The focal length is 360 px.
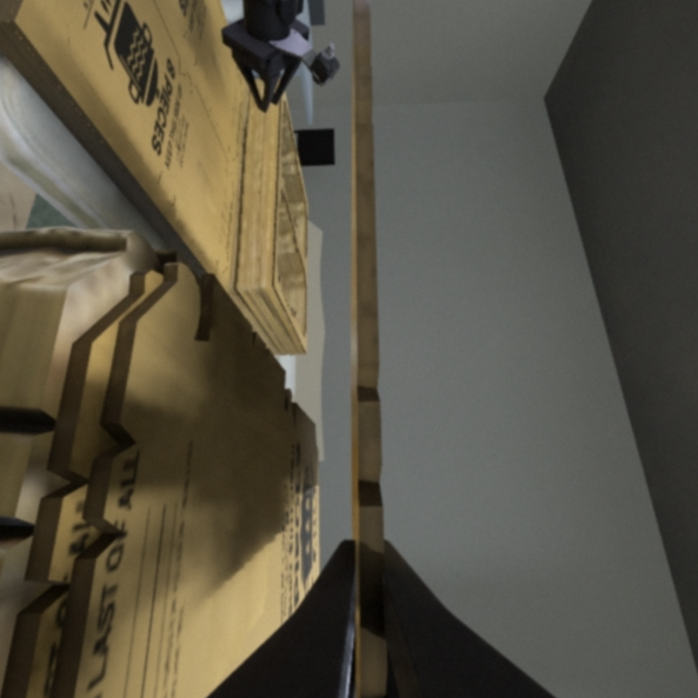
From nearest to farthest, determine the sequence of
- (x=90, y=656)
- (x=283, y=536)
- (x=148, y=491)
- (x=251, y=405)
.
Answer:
(x=90, y=656), (x=148, y=491), (x=251, y=405), (x=283, y=536)

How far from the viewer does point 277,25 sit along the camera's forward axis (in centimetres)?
44.1

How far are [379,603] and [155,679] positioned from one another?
69mm

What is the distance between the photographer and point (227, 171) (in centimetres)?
65.0

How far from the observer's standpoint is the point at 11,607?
0.205 feet

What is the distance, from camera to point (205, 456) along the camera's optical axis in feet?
0.397

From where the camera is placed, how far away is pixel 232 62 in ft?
2.299

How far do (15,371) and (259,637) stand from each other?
0.542 ft

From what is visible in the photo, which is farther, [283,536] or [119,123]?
[119,123]

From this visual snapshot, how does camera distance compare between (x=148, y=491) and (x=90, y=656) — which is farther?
(x=148, y=491)

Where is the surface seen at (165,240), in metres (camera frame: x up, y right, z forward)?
(0.138, -0.235, 0.470)

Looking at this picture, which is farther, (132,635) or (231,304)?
(231,304)

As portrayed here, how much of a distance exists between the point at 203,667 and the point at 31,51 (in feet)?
1.268

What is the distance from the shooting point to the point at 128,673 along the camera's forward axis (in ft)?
0.257

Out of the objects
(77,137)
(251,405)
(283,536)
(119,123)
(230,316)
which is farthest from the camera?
(119,123)

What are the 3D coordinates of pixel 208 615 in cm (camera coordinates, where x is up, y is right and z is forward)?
(-8.6, -4.5, 11.8)

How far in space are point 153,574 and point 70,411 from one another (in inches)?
1.79

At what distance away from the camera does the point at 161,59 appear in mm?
434

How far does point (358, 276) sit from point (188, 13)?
0.670 meters

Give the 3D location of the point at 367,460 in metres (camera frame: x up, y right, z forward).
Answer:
(-0.020, 0.003, 0.067)

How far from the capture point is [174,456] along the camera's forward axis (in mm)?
101

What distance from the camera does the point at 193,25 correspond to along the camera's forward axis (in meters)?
0.528

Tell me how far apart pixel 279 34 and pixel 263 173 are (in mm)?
276
